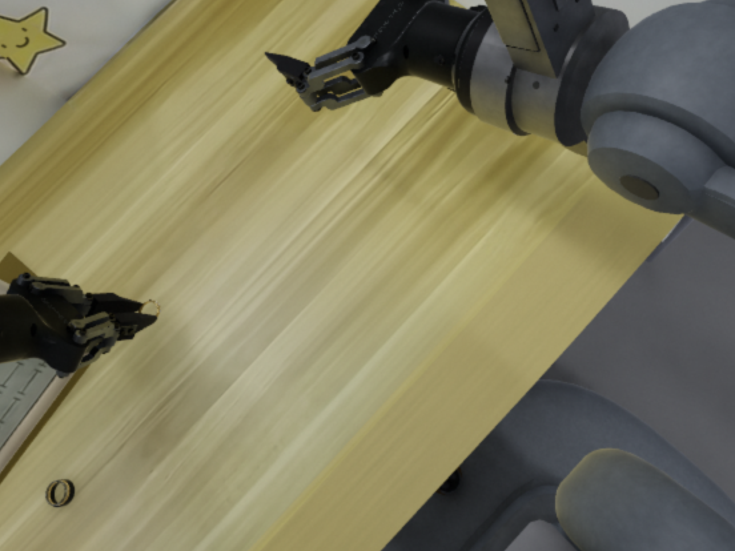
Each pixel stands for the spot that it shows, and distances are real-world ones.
* **direct distance the point at (29, 414)–the point at (641, 24):** 59.5 cm.
* **direct distance the point at (43, 57)–the point at (667, 254):** 117.7 cm.
* **direct distance the point at (690, 374)–the point at (368, 47):** 107.2 cm.
* **the point at (690, 374) z distance from camera:** 119.0 cm.
* **the point at (667, 254) distance from viewpoint:** 124.8 cm.
* **the point at (438, 75) depth value:** 35.7 cm.
* **the point at (43, 57) depth (from camera):** 62.2 cm.
* **depth reading for the point at (29, 414):** 56.8 cm.
